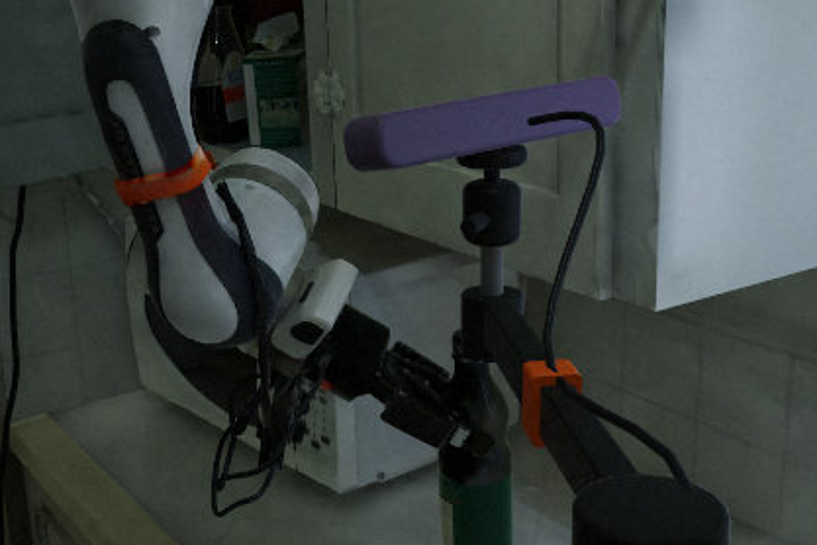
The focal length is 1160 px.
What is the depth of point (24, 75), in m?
1.373
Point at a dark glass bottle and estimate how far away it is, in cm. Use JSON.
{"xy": [463, 475], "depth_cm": 101.0}
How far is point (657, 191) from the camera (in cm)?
80.7
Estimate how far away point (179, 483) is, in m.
1.365
